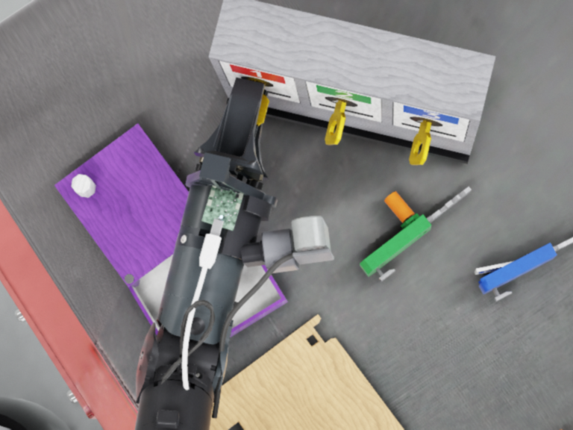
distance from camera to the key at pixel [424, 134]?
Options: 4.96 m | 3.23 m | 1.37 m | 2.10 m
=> 1.37 m
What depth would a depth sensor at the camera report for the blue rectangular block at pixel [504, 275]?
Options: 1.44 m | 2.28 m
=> 1.44 m
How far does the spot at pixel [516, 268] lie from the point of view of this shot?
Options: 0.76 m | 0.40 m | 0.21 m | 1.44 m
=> 1.44 m
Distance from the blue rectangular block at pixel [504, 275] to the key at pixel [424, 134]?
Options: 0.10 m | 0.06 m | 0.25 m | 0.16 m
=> 0.16 m
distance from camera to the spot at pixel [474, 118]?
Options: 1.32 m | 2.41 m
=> 1.32 m
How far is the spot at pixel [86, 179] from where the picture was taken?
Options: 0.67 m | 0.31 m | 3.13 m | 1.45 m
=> 1.45 m
